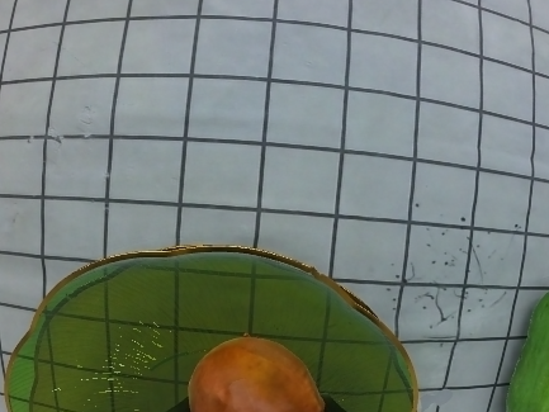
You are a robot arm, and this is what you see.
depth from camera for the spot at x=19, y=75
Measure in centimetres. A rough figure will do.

23 cm.

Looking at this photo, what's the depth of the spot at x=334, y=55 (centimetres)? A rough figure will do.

23 cm.

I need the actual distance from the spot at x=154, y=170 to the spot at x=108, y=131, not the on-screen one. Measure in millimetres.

39 mm.

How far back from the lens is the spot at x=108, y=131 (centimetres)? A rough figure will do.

23 cm.

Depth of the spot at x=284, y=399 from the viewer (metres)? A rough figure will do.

0.15 m.

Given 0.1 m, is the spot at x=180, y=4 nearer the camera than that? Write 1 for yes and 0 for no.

0

